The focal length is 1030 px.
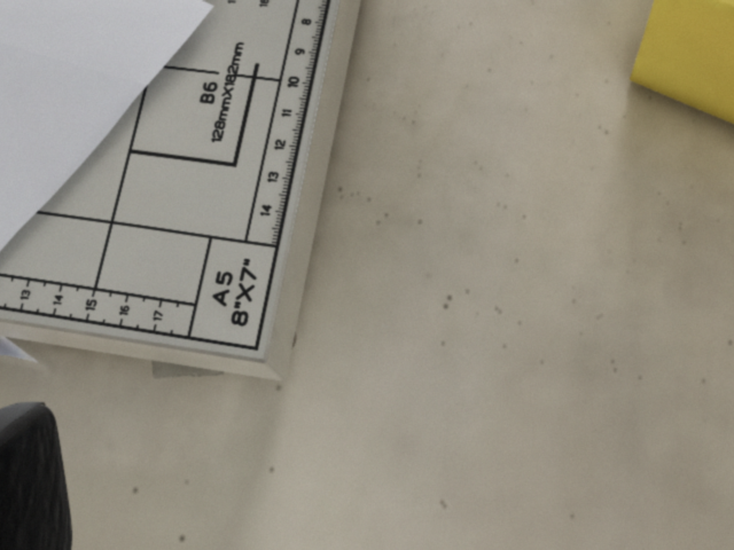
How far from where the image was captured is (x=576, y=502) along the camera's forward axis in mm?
297

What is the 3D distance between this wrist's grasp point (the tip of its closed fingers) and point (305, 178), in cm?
17.9

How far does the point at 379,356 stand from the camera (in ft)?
1.032

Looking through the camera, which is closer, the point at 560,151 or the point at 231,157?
the point at 231,157

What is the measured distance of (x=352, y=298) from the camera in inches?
12.60

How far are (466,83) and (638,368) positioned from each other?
106mm

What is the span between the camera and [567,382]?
1.006 feet

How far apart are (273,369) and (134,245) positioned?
0.053 metres

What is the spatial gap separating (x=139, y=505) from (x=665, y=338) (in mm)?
165

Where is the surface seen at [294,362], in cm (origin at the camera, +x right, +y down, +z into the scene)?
(-2.2, 2.7, 31.7)

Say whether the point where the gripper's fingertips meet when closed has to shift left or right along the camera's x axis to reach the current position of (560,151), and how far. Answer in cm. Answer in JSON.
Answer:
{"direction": "right", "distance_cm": 5.3}

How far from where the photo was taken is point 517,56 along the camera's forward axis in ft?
1.102

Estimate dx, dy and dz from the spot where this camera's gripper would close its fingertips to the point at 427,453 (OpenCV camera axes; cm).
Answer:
(1.0, 3.0, 18.0)

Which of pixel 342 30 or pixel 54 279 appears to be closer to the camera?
pixel 54 279

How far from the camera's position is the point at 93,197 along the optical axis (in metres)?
0.299

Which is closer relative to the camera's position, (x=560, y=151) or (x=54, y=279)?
(x=54, y=279)

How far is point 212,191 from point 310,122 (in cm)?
3.5

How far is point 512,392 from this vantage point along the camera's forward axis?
307mm

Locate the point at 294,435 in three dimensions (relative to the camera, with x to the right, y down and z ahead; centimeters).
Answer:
(-2.2, 4.8, 31.1)

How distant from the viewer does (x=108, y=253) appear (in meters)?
0.294

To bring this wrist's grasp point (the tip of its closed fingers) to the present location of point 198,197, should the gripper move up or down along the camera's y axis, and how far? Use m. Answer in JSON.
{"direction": "up", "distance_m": 0.045}

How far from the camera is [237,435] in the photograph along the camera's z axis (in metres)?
0.312

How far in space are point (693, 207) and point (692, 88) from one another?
3.6 centimetres

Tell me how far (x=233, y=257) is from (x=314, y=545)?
0.289 feet

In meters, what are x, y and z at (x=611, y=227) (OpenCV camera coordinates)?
(0.075, -0.015, 0.318)
